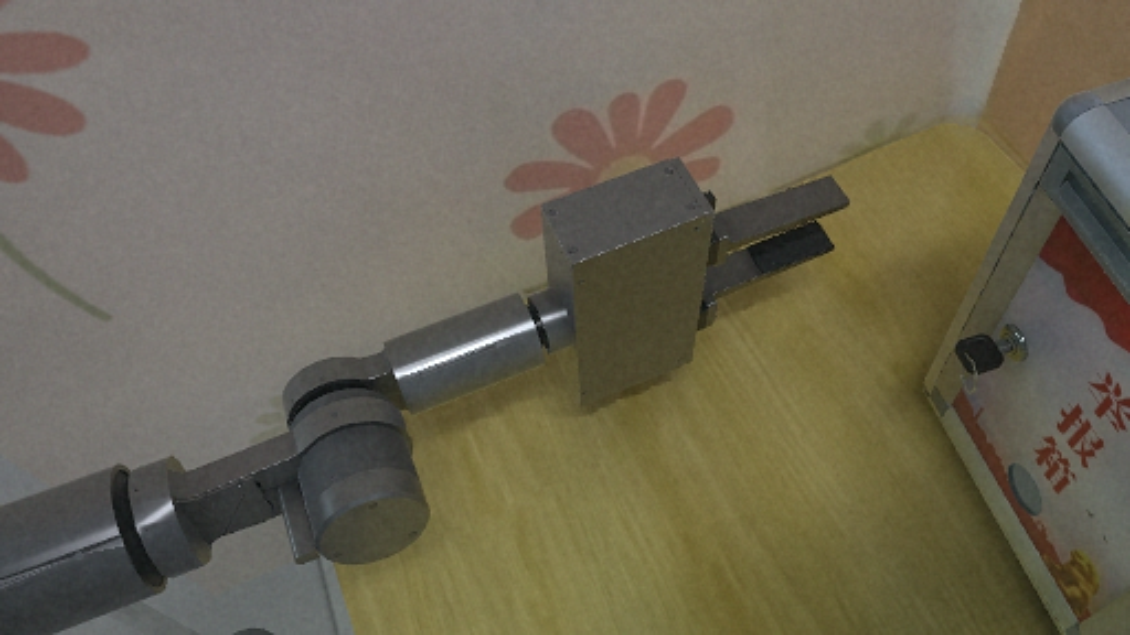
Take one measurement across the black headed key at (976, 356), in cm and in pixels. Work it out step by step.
Physical size: about 2.2 cm
Opposite edges: (960, 339), (990, 370)
Size in pixels = sqrt((990 - 960)^2 + (370 - 339)^2) = 43 px
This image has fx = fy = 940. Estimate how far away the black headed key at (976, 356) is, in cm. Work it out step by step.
Depth = focal length * physical size / size in pixels = 940 * 2.2 / 43 = 48.1 cm
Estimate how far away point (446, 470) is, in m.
0.657
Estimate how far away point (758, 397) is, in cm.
66.3
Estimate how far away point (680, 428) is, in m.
0.657
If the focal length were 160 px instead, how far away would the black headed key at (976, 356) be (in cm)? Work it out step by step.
Depth = focal length * physical size / size in pixels = 160 * 2.2 / 43 = 8.2 cm
